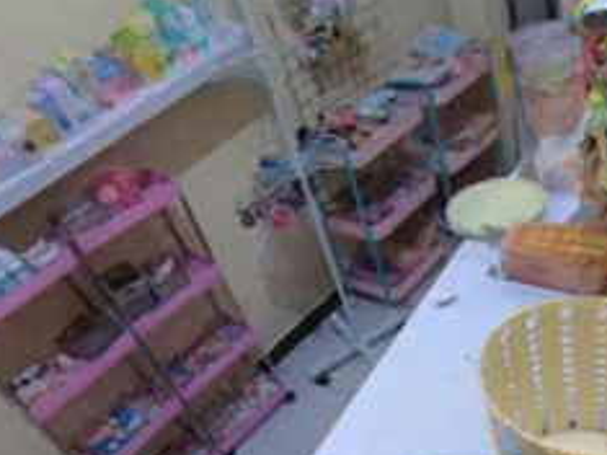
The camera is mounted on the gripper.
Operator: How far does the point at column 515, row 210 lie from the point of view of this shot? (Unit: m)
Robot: 0.454 metres
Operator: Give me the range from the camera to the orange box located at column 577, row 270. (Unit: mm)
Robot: 347 millimetres
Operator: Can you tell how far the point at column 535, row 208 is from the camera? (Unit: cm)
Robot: 44.7 centimetres
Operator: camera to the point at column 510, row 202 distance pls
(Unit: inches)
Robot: 18.4 inches
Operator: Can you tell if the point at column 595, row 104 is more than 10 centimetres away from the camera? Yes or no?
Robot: yes
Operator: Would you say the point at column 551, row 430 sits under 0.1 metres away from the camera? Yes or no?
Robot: no
